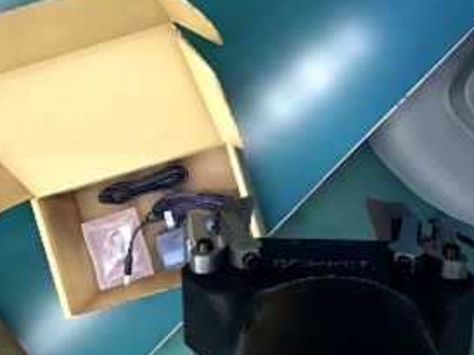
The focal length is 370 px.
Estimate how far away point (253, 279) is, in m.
0.110
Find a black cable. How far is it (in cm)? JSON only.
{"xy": [144, 186], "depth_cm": 32.8}
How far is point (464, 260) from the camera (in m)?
0.110
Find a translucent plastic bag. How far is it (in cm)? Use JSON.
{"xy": [106, 239], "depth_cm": 32.4}
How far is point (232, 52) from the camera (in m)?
0.344
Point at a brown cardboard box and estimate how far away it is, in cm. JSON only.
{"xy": [23, 134], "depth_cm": 25.1}
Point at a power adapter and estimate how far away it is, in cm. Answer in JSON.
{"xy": [173, 232], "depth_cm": 31.6}
